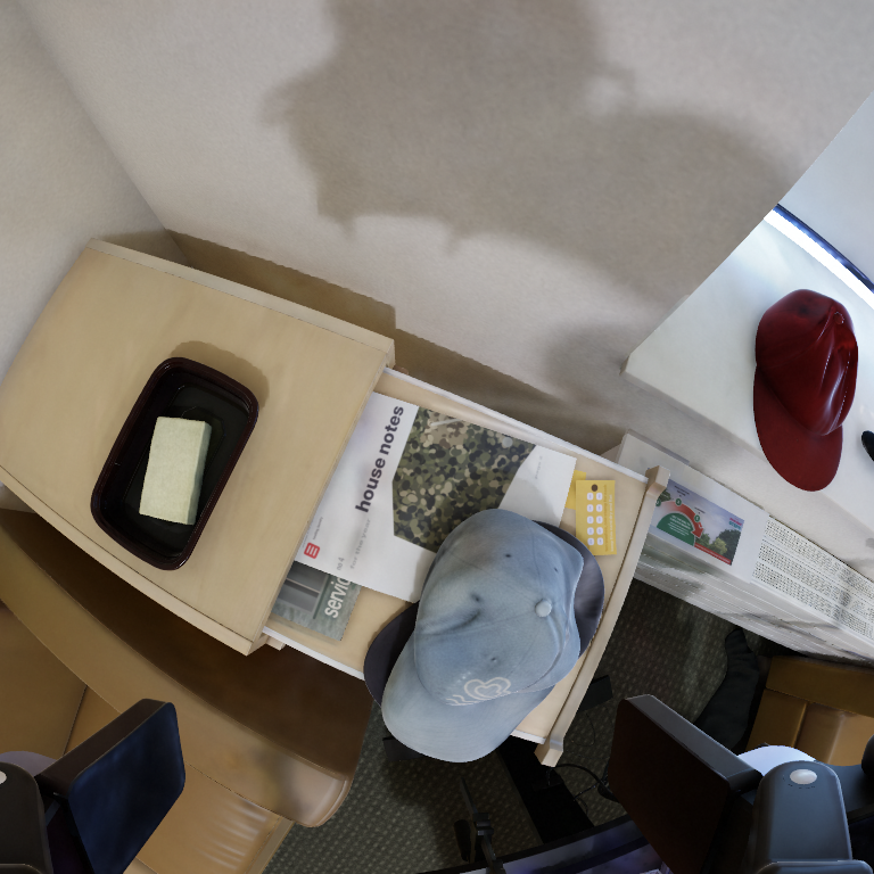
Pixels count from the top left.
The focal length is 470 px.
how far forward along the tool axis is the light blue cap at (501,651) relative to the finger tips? Around 12.3 in forward.
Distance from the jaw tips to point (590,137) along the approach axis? About 5.1 in along the axis.
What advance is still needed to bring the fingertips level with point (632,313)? About 11.5 in.
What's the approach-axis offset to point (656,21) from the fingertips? 0.9 in in the pointing direction.
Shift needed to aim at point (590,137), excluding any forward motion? About 5.3 in right and 11.5 in up.
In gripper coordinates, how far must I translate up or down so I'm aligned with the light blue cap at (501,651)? Move 3.4 in down.
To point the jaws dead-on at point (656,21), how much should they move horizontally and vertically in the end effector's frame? Move 5.6 in right and 11.7 in up.
